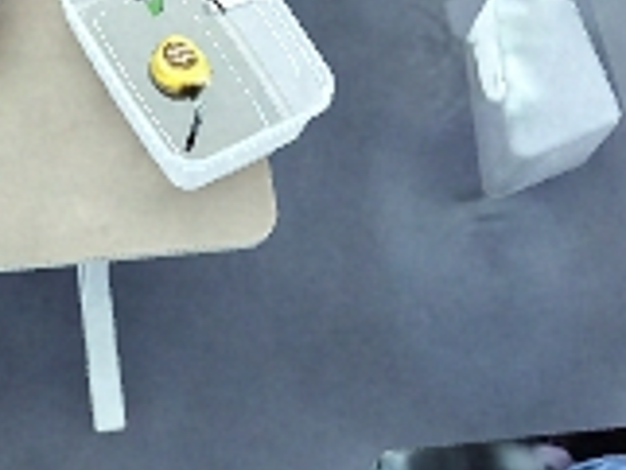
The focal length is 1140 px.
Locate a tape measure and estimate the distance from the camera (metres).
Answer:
(184, 71), 1.300 metres

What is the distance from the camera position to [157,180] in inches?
50.85

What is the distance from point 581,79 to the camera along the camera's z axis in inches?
91.18

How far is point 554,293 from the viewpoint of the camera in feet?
7.651

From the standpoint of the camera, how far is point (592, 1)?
264.6 cm

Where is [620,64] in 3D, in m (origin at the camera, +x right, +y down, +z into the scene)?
(0.651, -0.369, 2.588)

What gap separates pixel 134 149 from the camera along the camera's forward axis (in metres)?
1.303

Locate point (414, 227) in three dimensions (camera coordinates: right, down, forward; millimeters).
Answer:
(196, -15, 2338)

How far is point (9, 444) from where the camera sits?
201.2 centimetres

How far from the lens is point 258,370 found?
7.072ft

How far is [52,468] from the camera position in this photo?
6.593 feet
